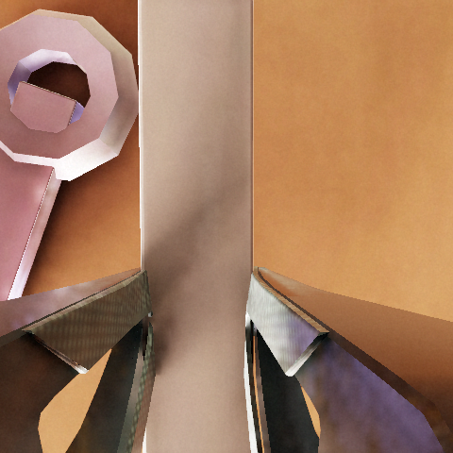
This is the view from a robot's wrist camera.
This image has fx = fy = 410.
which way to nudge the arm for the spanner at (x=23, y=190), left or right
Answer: left
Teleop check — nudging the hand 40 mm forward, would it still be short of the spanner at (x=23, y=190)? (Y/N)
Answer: Y
